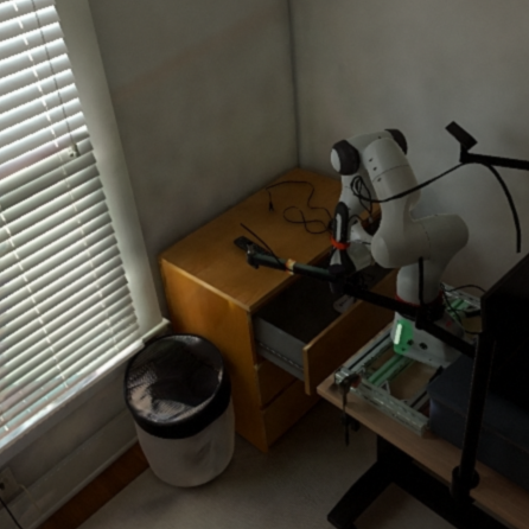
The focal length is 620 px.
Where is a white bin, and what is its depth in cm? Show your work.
Pixel: (211, 440)
Edge pixels: (147, 460), (233, 412)
Size in pixels = sqrt((233 - 147)^2 + (460 - 412)^2) = 98 px
Actual size ≈ 36.6 cm
Depth = focal length * actual size / size in pixels = 620 * 36.6 / 98 = 231.6 cm
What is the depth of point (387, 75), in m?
2.24
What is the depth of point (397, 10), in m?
2.09
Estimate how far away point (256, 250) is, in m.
2.20
